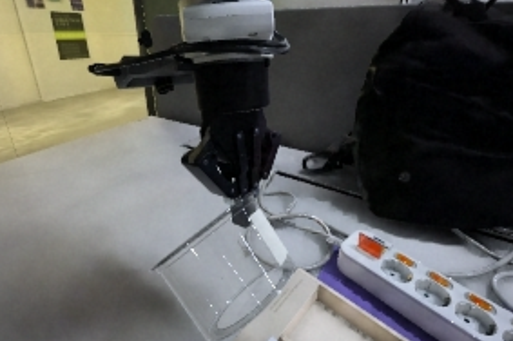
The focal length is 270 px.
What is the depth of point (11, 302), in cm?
36.9
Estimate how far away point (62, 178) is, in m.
0.675
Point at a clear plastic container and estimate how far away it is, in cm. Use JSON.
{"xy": [212, 287], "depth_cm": 19.9}
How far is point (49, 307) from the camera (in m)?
0.362
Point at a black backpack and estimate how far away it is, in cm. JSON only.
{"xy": [441, 107], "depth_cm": 45.8}
